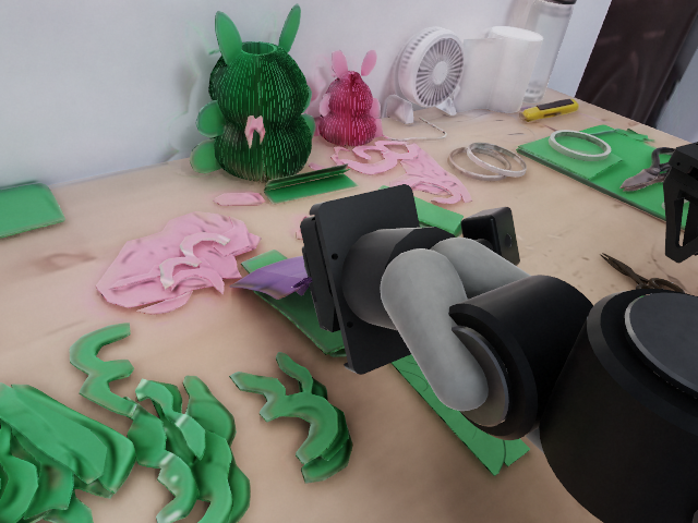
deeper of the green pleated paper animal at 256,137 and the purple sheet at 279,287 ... the green pleated paper animal
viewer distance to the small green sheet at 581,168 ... 684 mm
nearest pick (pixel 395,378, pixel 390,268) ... pixel 390,268
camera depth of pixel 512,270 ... 236 mm
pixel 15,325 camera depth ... 387 mm
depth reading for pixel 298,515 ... 295 mm
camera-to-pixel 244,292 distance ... 440 mm
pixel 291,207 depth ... 554 mm
